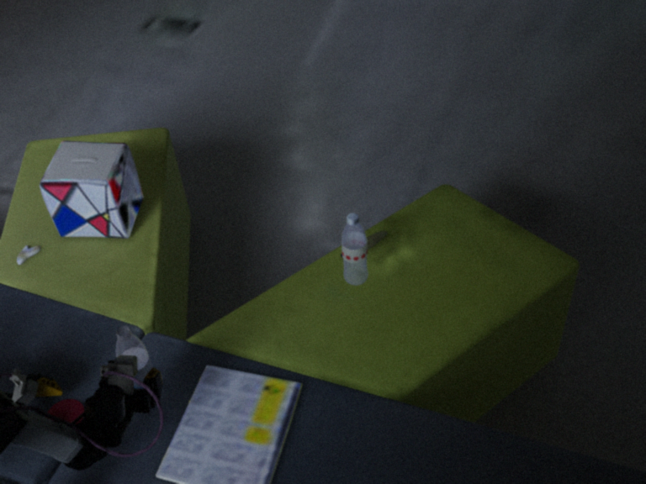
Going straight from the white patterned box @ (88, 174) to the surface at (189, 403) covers 0.72 m.
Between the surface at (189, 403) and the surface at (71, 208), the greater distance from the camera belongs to the surface at (71, 208).
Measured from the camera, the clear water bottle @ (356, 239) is 1.87 m away.
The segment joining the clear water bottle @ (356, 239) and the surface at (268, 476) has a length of 0.60 m.
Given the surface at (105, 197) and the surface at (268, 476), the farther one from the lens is the surface at (105, 197).
